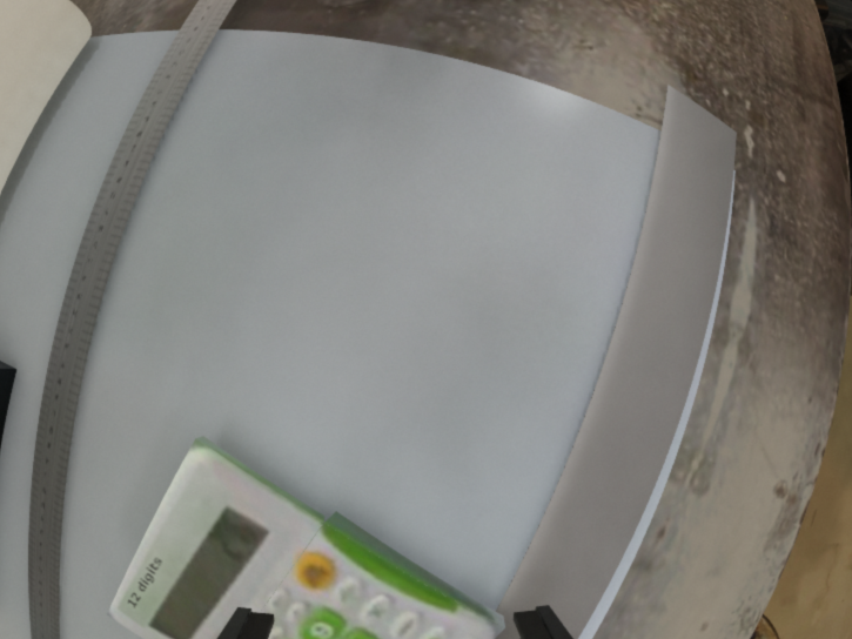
Prompt: Work out how far left or right pixel (684, 185) is from the claw. Reply in plain English.
Response: About 141 mm to the right.

Prompt: How far from the tips of my gripper is the long light grey strip at pixel (603, 512)? Reply in plain English.
Response: About 102 mm straight-line.

Prompt: wrist view, how much up or down to line the jaws with pixel (684, 185)? Reply in plain English.
Response: Pixel (684, 185) is 171 mm up.

Prompt: Give the up/down error between the gripper's forward axis and pixel (465, 79), measured in the wrist camera view. Reply in plain English.
Response: That's 224 mm up, gripper frame.

Prompt: gripper has to go left to reach pixel (465, 79)? (Y/N)
Response: N.

Prompt: What is the forward (approach-axis) distance from the jaw tips to pixel (684, 185)? Reply in plain English.
Response: Roughly 50 mm.

Prompt: How far ahead along the tool axis is pixel (465, 79) from the TCP? Reply in plain English.
Response: Around 74 mm to go.

